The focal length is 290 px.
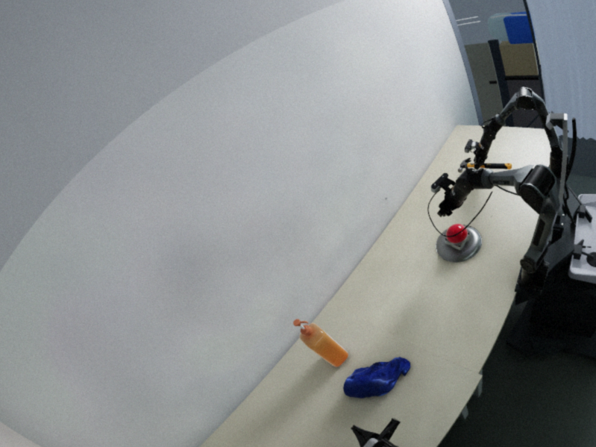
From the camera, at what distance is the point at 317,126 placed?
0.99m

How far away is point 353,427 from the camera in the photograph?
58.9cm

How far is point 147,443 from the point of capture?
803mm

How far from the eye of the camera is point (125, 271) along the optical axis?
0.71 m

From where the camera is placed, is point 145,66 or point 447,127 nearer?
point 145,66

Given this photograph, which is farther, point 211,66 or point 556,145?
point 556,145

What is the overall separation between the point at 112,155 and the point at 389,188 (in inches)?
44.92

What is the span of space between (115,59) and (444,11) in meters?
1.93

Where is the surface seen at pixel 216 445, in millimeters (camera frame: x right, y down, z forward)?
(-366, 928, 926)

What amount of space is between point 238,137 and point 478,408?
1.68 meters

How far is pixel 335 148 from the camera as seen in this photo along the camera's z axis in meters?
1.06

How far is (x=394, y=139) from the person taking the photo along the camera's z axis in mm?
1262

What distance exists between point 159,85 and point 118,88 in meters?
0.12

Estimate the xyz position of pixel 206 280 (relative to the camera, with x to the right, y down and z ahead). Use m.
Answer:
(-0.289, 0.180, 0.868)

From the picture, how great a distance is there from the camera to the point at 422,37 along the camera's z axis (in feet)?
4.12

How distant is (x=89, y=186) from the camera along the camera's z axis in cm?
61.2

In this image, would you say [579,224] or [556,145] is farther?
[556,145]
